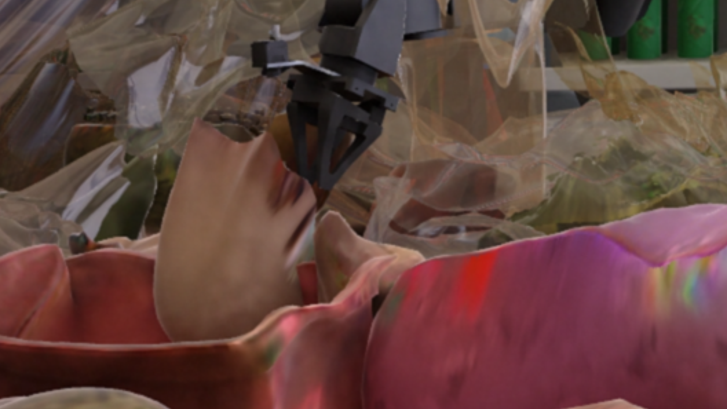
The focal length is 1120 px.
Question: What is the distance between the point at 679,320 and the point at 327,149, measured point to point in cm?
Answer: 53.8

Question: quick check: the point at 327,149 or the point at 698,227 closer to cam?
Answer: point at 698,227

Question: Please identify which of the point at 679,320 and the point at 6,382 is nearest the camera.
Answer: point at 679,320

Question: Tell me the distance from the camera to the point at 81,364. Answer in cm.
Answer: 59.7

